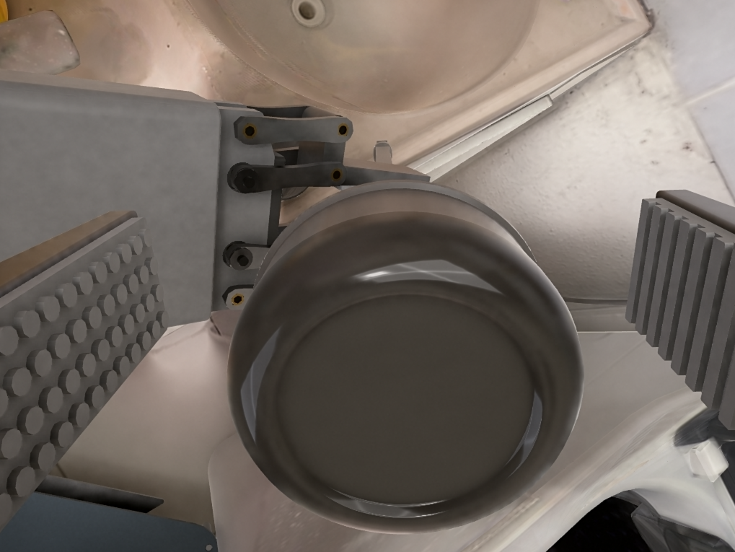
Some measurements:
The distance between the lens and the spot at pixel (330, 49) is 0.78 m.
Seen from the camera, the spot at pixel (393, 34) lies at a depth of 0.80 m.
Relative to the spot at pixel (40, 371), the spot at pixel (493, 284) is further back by 0.05 m.
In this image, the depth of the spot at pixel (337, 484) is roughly 0.13 m.
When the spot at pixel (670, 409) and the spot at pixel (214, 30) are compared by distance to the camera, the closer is the spot at pixel (670, 409).
